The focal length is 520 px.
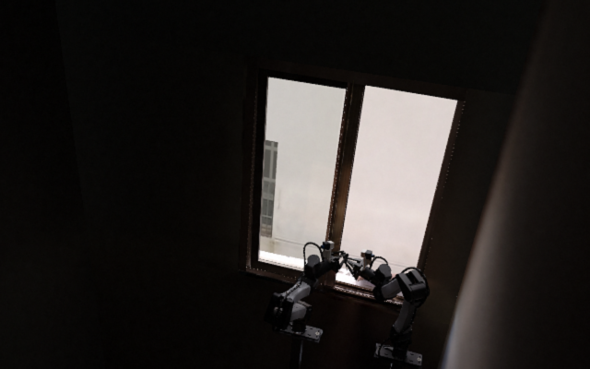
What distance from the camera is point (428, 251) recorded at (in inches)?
92.27

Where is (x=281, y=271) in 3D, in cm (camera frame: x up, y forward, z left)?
(-44.6, 264.1, 6.8)

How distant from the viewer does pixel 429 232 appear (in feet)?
7.55

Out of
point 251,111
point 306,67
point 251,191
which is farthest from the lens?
point 251,191

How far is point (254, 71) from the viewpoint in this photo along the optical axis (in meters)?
2.19

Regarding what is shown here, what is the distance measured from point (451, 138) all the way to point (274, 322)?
3.349ft

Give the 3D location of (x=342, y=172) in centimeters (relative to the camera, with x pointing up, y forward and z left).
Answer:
(5.5, 229.7, -21.2)

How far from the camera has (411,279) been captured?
7.083 ft

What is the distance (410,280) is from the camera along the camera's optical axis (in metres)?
2.15

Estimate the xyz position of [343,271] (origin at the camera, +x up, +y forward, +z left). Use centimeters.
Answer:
(-47.4, 280.7, -26.4)

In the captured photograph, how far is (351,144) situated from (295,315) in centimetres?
77.7

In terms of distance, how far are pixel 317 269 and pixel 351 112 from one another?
2.314ft

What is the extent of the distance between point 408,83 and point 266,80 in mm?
596

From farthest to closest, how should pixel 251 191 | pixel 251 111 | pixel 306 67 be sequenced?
pixel 251 191 > pixel 251 111 > pixel 306 67

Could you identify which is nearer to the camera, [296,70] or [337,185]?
[296,70]

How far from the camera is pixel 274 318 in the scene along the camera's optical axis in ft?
6.65

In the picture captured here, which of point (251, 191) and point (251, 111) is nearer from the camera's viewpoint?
point (251, 111)

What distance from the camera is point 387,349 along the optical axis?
2.29m

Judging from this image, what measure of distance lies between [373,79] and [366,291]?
1.10m

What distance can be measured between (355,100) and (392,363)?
115.2 centimetres

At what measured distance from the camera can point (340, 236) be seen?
2450 millimetres

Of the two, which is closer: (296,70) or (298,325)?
(296,70)

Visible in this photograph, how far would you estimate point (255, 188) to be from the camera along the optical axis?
2.46m
